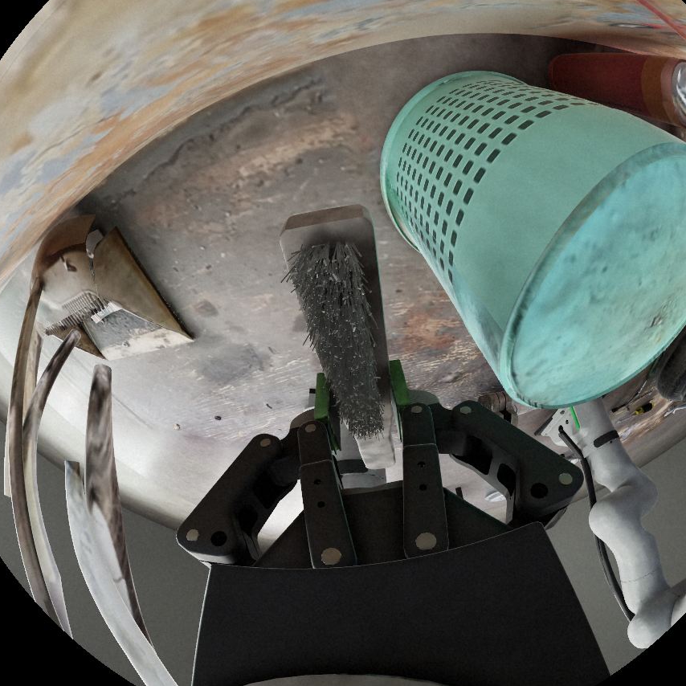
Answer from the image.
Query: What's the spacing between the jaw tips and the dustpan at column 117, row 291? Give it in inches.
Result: approximately 13.9 inches
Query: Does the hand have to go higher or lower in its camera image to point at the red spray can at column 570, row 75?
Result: up
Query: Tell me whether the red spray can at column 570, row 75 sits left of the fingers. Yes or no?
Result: no
